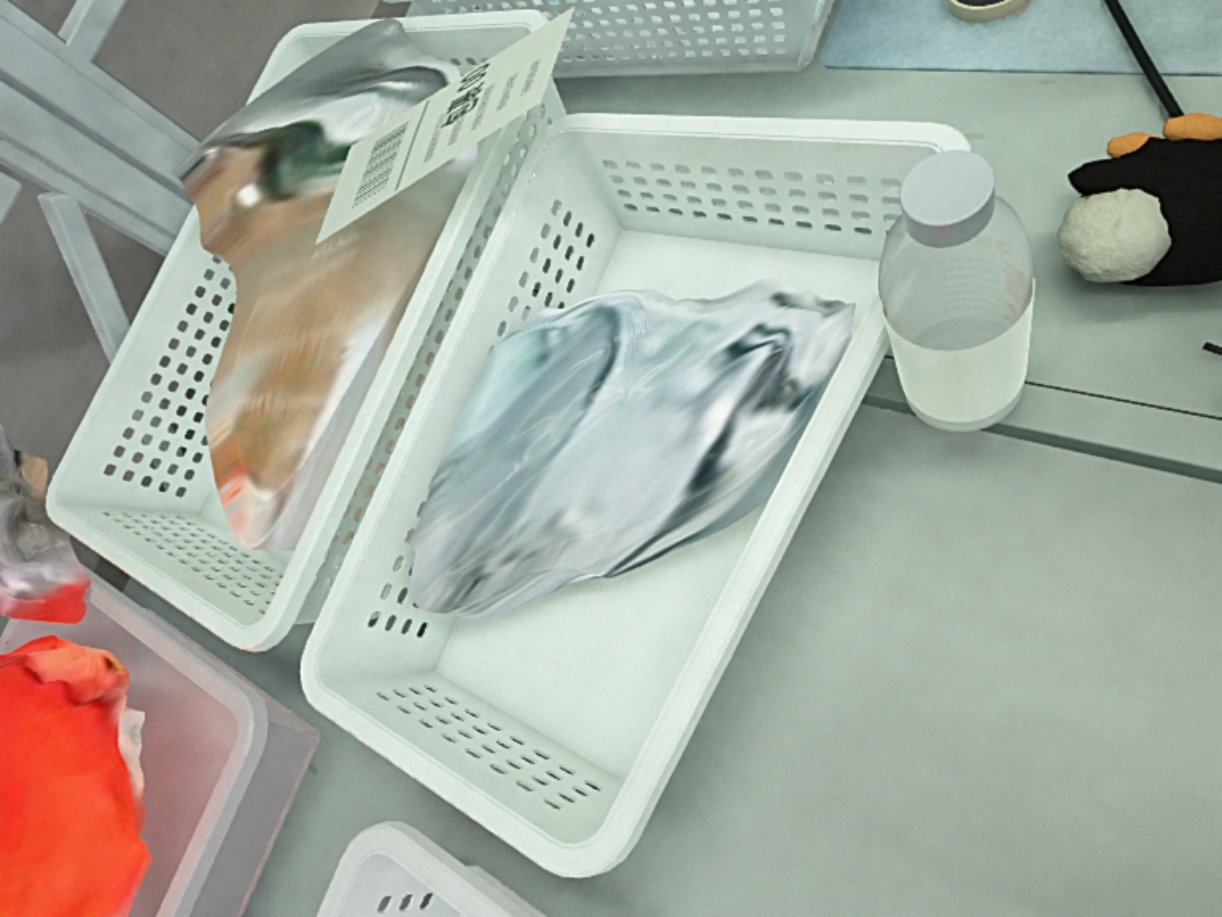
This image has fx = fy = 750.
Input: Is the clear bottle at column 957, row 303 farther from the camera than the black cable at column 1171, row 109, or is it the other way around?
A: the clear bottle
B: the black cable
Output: B: the black cable
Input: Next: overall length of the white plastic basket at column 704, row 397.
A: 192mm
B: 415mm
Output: B: 415mm
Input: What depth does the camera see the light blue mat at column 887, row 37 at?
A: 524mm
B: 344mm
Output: A: 524mm
